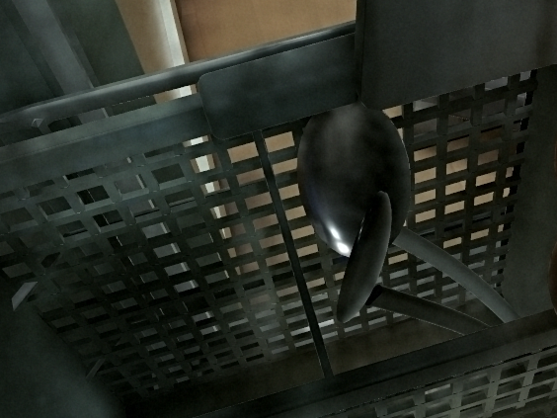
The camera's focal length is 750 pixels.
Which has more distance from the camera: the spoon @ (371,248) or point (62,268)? Point (62,268).
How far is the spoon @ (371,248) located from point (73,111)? 9.2cm.
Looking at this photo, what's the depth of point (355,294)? 17.5cm.
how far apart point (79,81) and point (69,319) 12.7cm.
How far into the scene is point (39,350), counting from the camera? 24.9cm.
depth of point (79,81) 25.1cm.
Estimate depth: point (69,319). 33.6cm.
